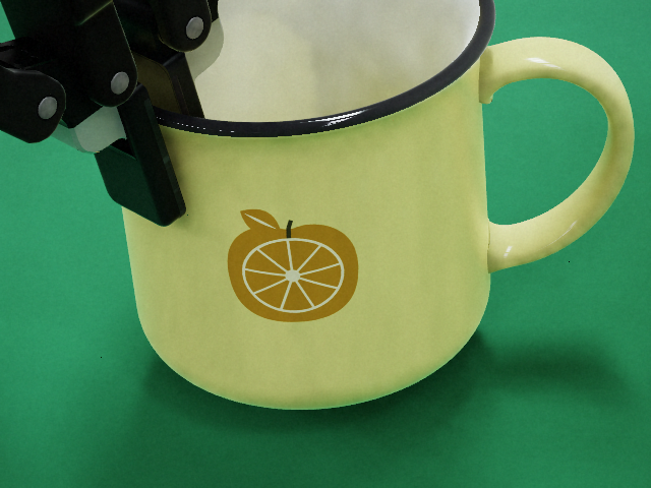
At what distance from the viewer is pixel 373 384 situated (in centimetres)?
58.3

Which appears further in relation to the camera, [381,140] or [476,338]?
[476,338]

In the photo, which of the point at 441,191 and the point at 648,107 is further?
the point at 648,107

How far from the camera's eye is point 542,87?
28.47 inches

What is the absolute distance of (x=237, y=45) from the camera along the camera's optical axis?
621mm

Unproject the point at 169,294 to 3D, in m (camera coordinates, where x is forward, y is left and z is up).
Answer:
(0.581, 0.036, -0.012)

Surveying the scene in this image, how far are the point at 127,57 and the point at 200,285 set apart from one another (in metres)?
0.067

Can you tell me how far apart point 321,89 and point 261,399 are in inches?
3.51

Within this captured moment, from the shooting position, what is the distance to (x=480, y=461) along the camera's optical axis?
23.20 inches

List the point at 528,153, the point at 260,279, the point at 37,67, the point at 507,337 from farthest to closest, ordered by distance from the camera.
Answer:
the point at 528,153
the point at 507,337
the point at 260,279
the point at 37,67

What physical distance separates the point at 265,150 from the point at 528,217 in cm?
14.5

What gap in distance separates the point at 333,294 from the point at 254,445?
0.056 meters

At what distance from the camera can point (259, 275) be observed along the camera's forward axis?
0.563 m

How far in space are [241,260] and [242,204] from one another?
0.015 metres

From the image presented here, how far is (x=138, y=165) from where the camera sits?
21.60 inches

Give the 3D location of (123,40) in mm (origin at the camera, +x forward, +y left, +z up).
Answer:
(525, 42, 43)

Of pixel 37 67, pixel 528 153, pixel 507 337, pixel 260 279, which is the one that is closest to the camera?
pixel 37 67

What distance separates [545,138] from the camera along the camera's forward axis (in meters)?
0.701

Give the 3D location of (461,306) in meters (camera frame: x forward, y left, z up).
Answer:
(0.590, -0.032, -0.015)

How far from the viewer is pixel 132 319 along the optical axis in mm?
650

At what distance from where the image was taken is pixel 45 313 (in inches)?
25.79

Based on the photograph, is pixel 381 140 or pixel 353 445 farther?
pixel 353 445
